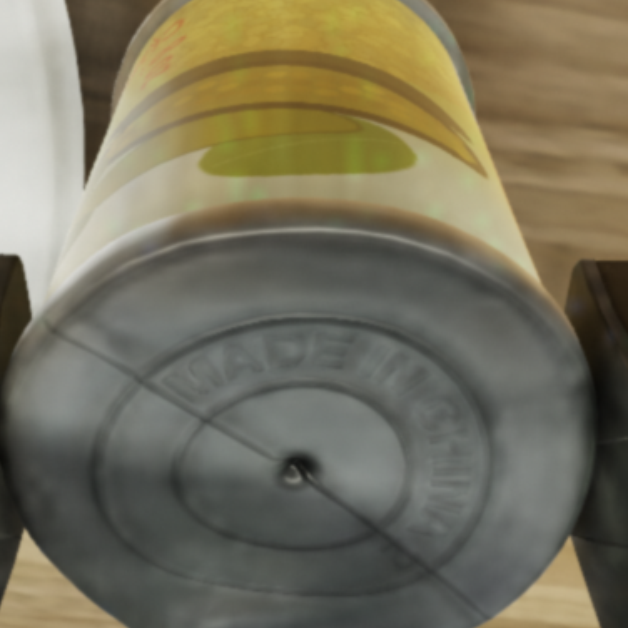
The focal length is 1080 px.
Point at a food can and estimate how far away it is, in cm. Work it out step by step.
Location: (231, 440)
Opposite edges: (47, 293), (549, 293)
Size in pixels = 549 - 47 = 502 px
Physical size ~ 3.4 cm
Distance from the camera = focal length * physical size / size in pixels = 1080 * 3.4 / 502 = 7.3 cm
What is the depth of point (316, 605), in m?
0.089
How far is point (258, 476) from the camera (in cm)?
8.1
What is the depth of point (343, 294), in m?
0.072
